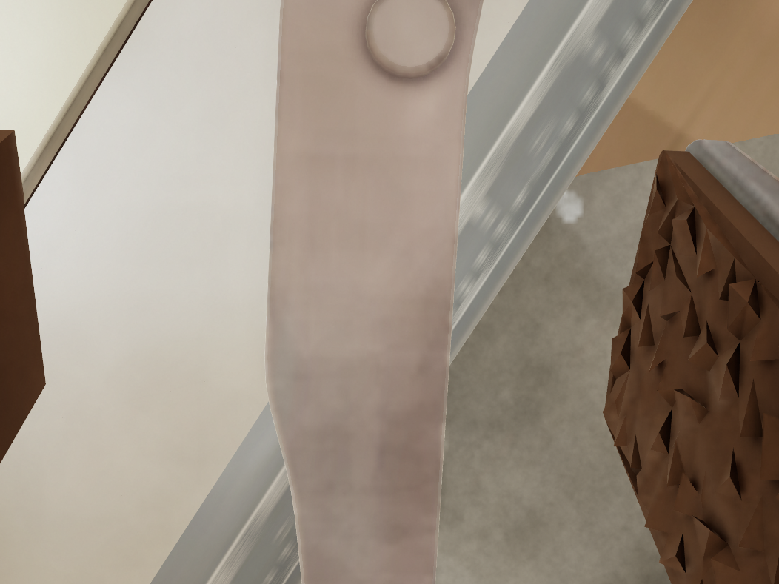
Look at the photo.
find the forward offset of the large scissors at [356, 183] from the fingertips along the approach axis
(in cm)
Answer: About 2.8 centimetres.
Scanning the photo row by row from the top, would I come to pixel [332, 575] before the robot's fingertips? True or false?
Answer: False.
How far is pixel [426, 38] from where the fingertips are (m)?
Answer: Pixel [426, 38] is 0.037 metres away.
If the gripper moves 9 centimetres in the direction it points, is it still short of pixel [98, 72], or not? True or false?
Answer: True.
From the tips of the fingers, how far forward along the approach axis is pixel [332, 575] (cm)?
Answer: Something like 0.9 centimetres.
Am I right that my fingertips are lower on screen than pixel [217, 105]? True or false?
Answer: True.
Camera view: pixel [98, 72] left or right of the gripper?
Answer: Going by the photo, left.
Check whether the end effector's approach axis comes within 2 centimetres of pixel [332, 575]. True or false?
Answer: False.
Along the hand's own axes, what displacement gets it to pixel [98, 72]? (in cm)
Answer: You'd move 6.6 centimetres left, 2.1 centimetres down and 17.9 centimetres forward.
